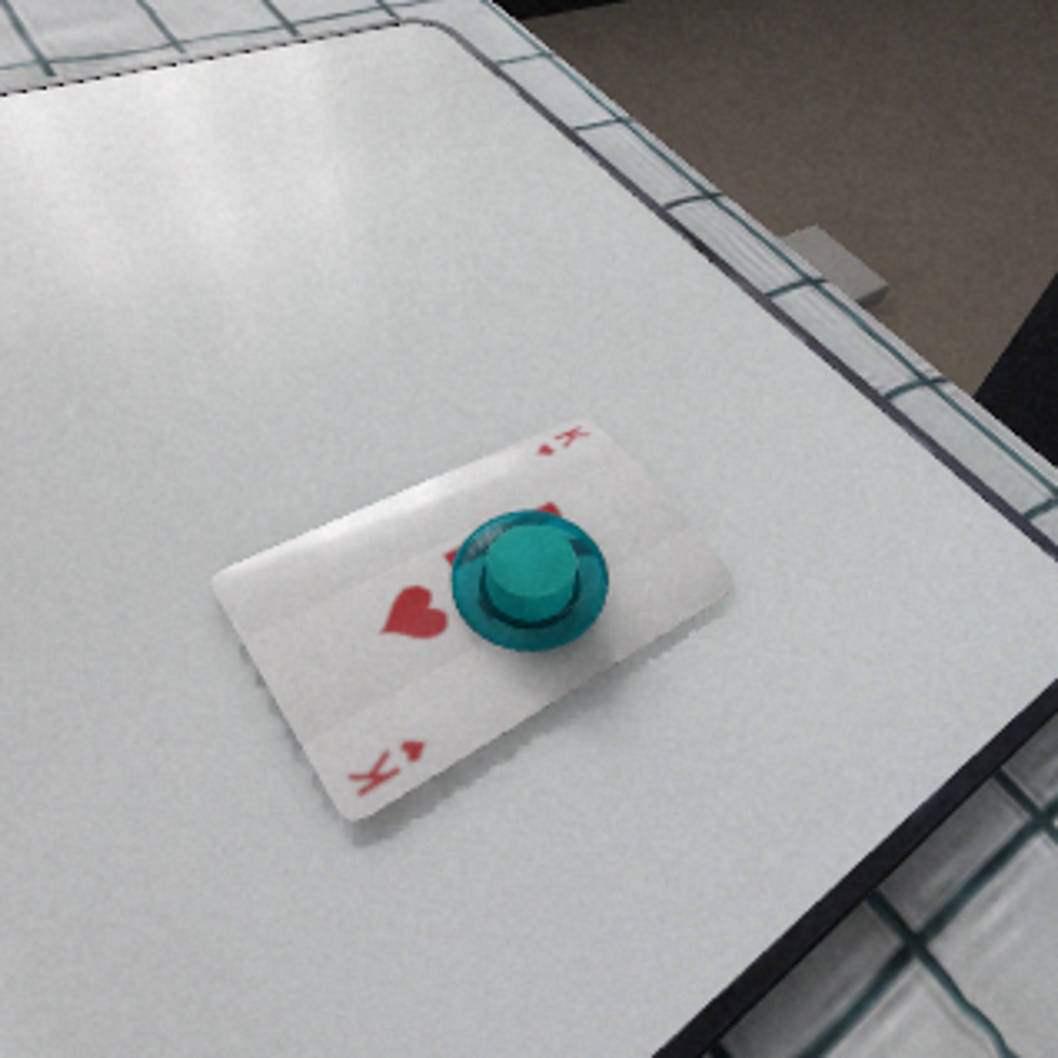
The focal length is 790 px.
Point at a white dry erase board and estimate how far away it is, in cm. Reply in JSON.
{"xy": [108, 983], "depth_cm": 11.3}
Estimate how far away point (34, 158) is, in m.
0.209
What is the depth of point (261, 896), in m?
0.121
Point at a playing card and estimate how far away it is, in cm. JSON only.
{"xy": [420, 673], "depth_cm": 14.1}
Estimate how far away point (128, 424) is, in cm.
16.6
